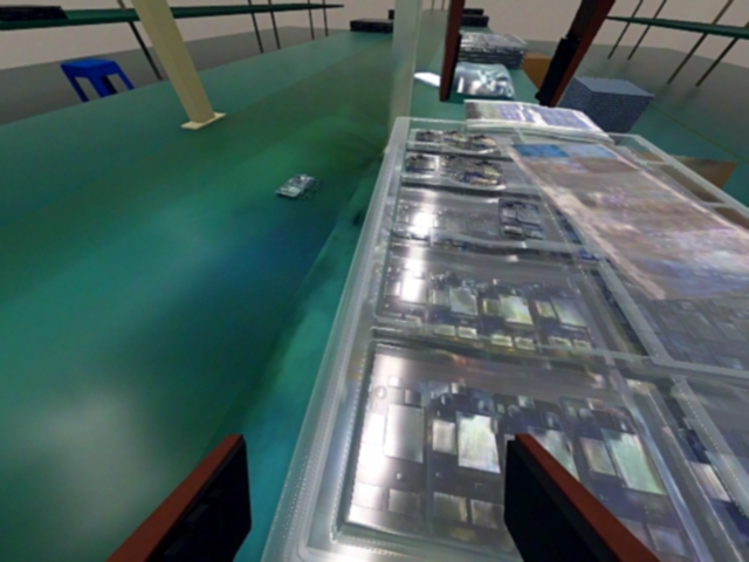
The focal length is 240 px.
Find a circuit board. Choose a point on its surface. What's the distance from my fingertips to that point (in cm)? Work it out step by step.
Where the fingertips would meet: at (379, 479), depth ≈ 6.8 cm
Circuit board: at (524, 219), depth ≈ 20.5 cm
Ahead = object depth − fingertip depth = 20.5 − 6.8 = 13.7 cm
Right of the fingertips ≈ 12.9 cm
Down from the fingertips ≈ -11.0 cm
Distance = √(ahead² + right² + down²) = √(13.7² + 12.9² + (-11.0)²) = 21.8 cm
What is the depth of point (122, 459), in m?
0.153
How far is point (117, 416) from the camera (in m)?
0.168
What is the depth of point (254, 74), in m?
0.867
